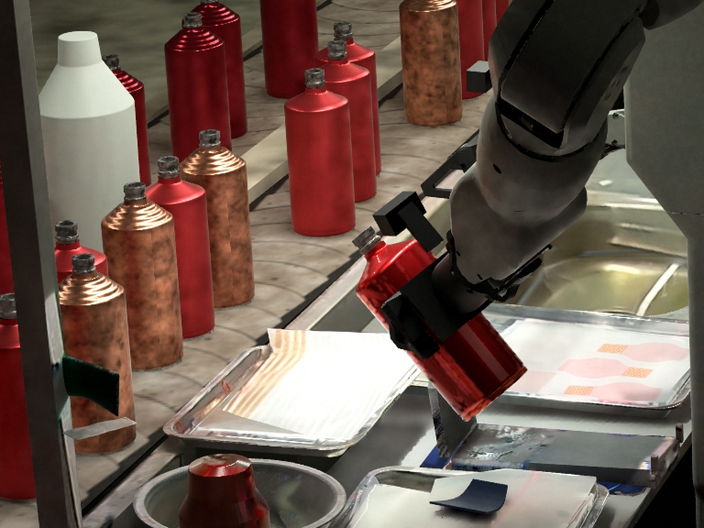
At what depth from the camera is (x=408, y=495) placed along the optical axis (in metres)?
3.342

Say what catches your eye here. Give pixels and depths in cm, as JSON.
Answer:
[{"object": "white striped sheet", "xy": [310, 366], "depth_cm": 357.8}, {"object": "copper bottle", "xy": [432, 72], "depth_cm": 449.8}]

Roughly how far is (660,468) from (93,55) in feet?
2.840

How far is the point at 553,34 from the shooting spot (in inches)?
102.38

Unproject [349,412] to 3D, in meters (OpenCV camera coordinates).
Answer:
(-0.002, 0.155, 3.469)

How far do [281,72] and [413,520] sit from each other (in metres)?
1.512

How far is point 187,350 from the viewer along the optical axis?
371.4cm

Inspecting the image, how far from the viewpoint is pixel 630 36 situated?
2.615 metres

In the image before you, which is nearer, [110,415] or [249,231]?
[110,415]

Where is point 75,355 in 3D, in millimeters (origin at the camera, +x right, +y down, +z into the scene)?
(-282, 93, 3391)

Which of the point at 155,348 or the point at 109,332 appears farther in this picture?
the point at 155,348

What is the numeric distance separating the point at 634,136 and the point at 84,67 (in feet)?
2.665

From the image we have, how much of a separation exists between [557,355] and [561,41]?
117.8cm

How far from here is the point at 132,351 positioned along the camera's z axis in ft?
11.980

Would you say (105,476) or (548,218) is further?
(105,476)

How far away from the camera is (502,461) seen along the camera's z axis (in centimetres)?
342.7

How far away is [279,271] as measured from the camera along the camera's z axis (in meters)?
3.963

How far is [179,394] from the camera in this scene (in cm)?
358.0
